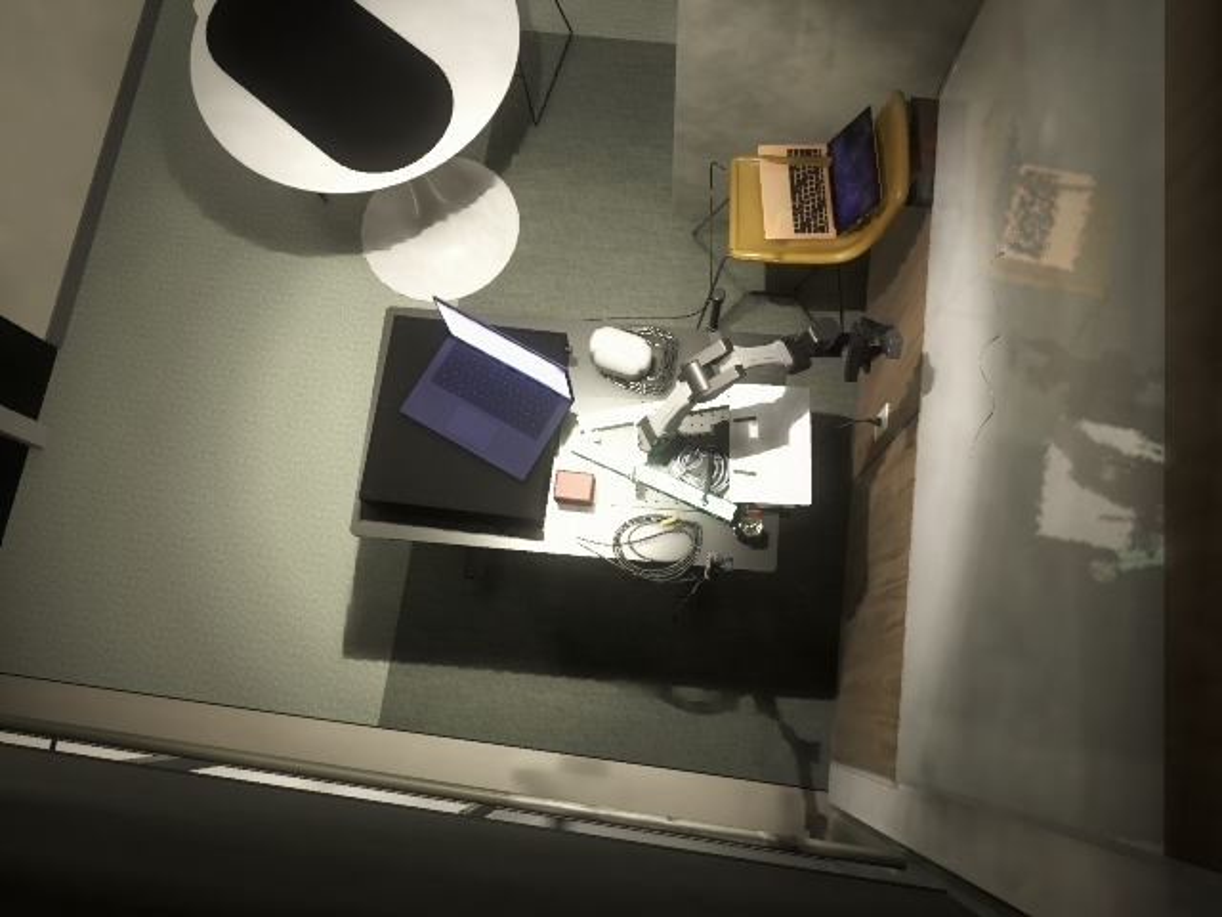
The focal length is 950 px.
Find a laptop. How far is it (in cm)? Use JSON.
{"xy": [476, 405], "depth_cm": 229.1}
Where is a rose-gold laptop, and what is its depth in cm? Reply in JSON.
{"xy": [797, 190], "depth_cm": 277.1}
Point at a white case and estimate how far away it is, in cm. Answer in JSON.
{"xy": [610, 354], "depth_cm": 234.1}
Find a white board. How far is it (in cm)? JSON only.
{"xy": [757, 469], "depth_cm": 230.9}
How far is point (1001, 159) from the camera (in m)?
2.000
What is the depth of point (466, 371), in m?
2.314
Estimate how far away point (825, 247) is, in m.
2.734
